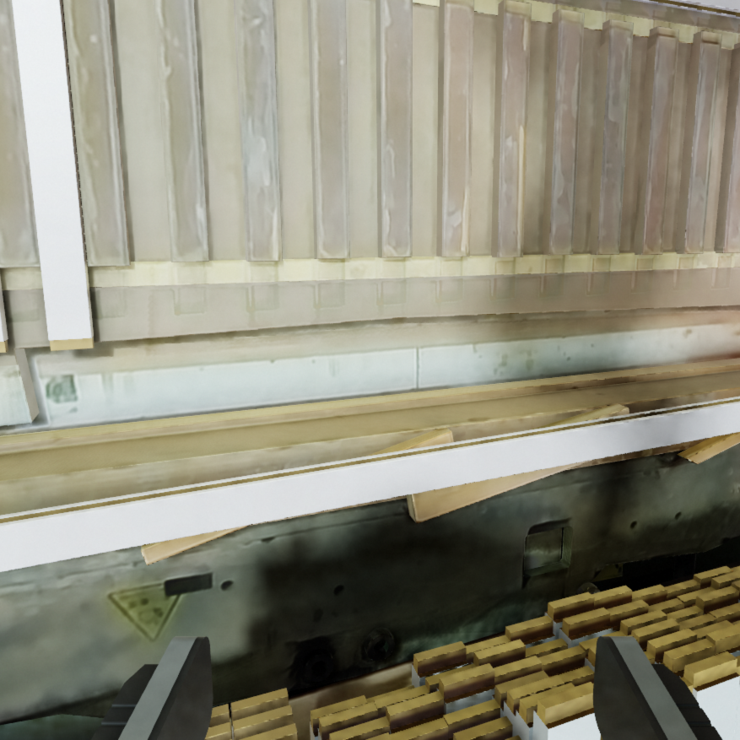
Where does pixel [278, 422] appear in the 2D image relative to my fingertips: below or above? above
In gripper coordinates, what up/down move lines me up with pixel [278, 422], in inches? down 1.1 inches
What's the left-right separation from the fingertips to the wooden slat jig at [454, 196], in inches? right 1.7 inches
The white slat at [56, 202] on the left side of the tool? yes
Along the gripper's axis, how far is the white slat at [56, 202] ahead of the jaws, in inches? 8.4 inches
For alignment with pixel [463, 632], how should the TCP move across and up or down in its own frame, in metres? right 0.056 metres, down 0.213 metres
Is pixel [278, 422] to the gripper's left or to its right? left
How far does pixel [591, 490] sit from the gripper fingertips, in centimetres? 38.3 centimetres
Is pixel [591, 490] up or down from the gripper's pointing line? down
